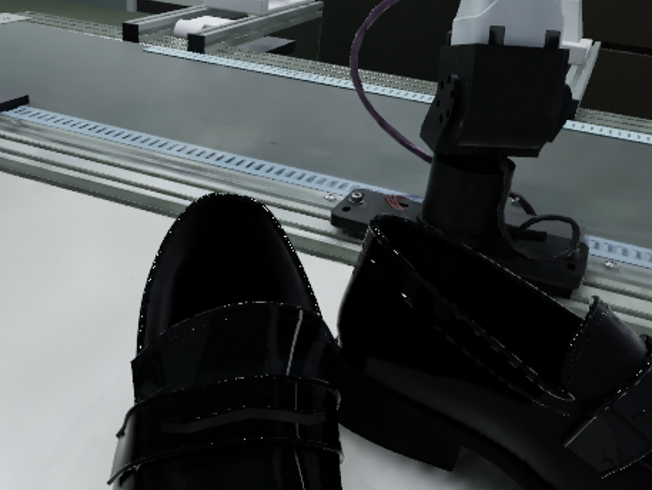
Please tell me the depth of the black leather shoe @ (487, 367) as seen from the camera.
32.3 centimeters
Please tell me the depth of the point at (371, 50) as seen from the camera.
173.9 centimeters
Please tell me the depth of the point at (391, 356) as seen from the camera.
35.1 centimeters
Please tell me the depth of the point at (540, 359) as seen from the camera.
39.0 centimeters
